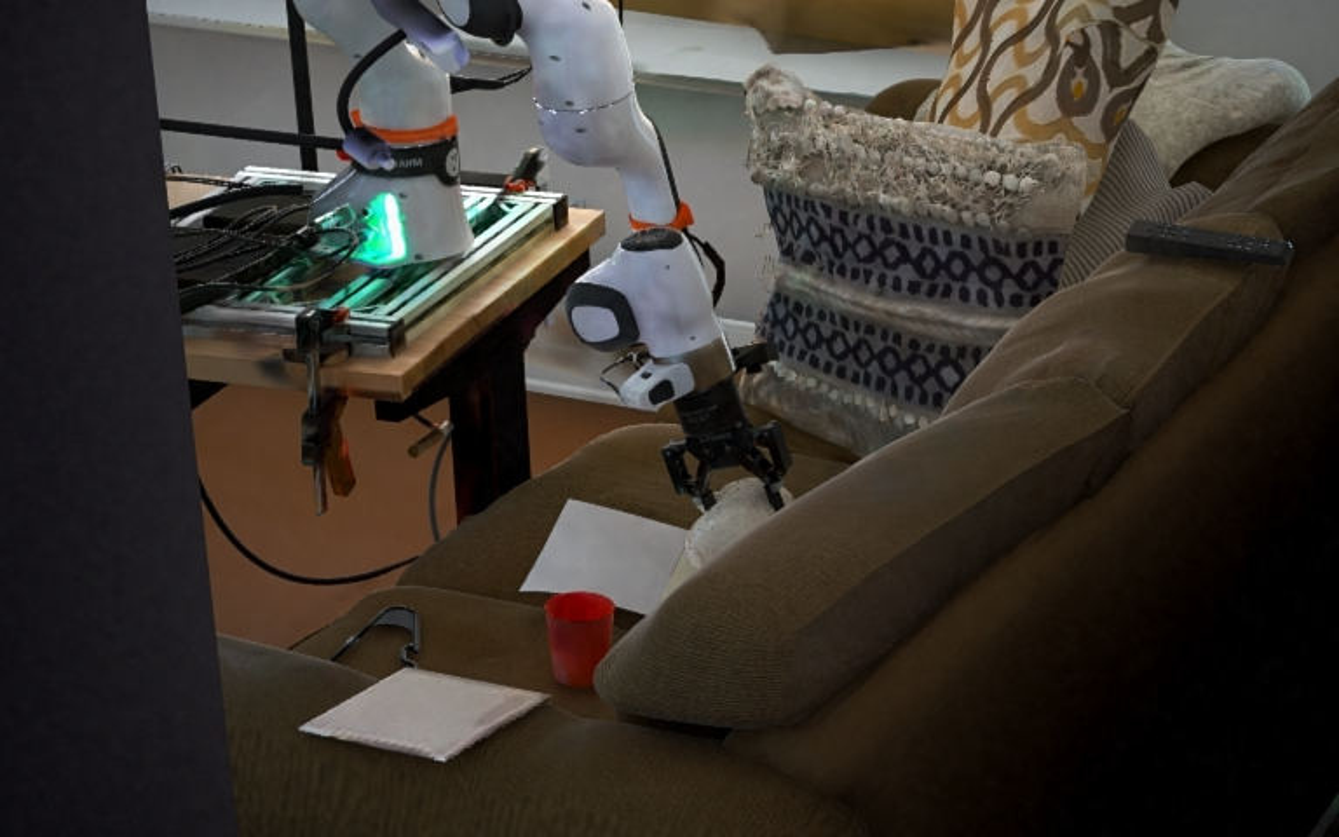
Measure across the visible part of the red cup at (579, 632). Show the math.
Real span ≈ 10.6 cm
Edge pixels: (579, 591), (579, 686)
Span in pixels = 686 - 591 = 95 px
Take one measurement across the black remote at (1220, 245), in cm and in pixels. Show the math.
Real span ≈ 18.2 cm
Edge pixels: (1126, 235), (1293, 253)
Span in pixels = √((1293 - 1126)² + (253 - 235)²) = 168 px
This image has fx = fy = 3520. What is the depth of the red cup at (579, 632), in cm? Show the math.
Distance from the camera = focal length × real span / span in pixels = 3520 × 10.6 / 95 = 392.8 cm
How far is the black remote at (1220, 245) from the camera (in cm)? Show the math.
Distance from the camera = focal length × real span / span in pixels = 3520 × 18.2 / 168 = 381.3 cm
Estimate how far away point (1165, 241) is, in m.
3.847
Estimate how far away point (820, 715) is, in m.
3.083
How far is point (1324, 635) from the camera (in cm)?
414.4
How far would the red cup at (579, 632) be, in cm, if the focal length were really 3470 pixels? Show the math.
Distance from the camera = focal length × real span / span in pixels = 3470 × 10.6 / 95 = 387.2 cm
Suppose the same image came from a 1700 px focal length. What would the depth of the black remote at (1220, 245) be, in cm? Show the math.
Distance from the camera = focal length × real span / span in pixels = 1700 × 18.2 / 168 = 184.2 cm
